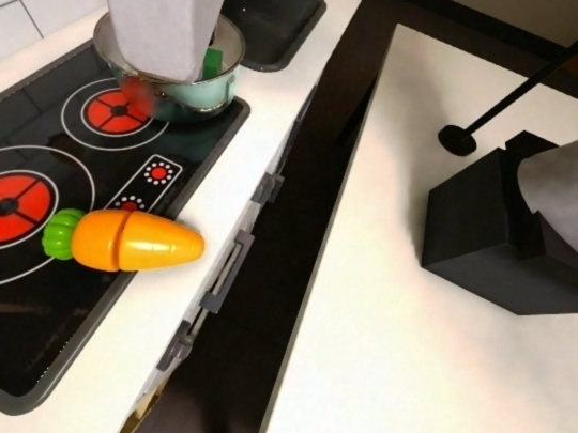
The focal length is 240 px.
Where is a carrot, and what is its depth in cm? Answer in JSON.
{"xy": [175, 246], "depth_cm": 14.7}
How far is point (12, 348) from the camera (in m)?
0.134
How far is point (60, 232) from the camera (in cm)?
13.4
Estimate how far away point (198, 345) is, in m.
0.614
